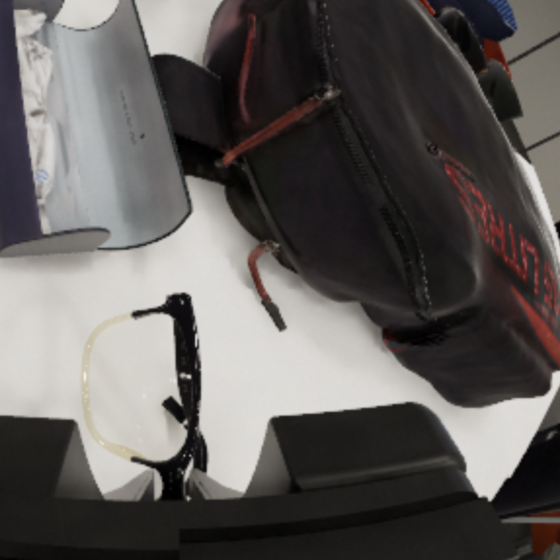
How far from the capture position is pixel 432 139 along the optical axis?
336mm

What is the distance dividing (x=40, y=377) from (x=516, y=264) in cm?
37.6

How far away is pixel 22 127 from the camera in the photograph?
0.657ft

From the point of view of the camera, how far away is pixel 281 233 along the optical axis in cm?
30.2

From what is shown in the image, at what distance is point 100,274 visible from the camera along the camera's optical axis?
246 millimetres

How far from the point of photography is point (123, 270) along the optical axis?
25.8 cm

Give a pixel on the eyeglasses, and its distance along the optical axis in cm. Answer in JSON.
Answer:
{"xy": [137, 404], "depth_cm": 15.1}

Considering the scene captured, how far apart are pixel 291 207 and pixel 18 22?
0.204 metres

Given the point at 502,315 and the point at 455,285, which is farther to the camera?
the point at 502,315

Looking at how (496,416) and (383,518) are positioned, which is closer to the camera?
(383,518)

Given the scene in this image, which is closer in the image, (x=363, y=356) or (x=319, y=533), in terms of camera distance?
(x=319, y=533)

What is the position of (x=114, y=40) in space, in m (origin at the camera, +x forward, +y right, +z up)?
(0.276, -0.104, 0.160)

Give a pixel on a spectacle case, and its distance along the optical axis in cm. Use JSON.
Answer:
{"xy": [116, 168], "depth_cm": 26.8}

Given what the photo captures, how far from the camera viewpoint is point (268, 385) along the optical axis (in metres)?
0.319

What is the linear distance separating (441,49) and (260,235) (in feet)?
0.767

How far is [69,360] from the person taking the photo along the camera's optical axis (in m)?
0.219

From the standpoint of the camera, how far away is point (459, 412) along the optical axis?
0.548 meters

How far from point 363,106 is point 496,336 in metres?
0.234

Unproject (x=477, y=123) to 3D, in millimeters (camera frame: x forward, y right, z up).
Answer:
(395, 183, 132)
